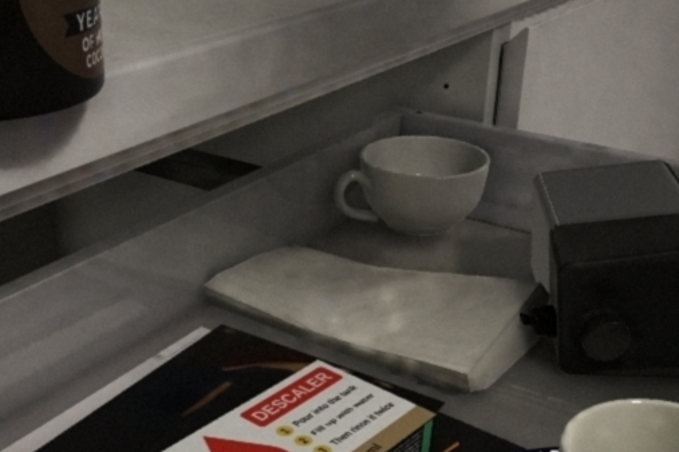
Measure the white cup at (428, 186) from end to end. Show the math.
Real span ≈ 9.2 cm
Edges: (360, 169), (480, 199)
Apparent span = √((480 − 360)² + (199 − 169)²) = 124 px
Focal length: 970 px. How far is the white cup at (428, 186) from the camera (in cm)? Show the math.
Distance from the camera = focal length × real span / apparent span = 970 × 9.2 / 124 = 72.0 cm
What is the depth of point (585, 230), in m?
0.562
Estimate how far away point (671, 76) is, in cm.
113.2
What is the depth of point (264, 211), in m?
0.669
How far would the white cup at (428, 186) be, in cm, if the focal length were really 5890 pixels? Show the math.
Distance from the camera = focal length × real span / apparent span = 5890 × 9.2 / 124 = 437.0 cm
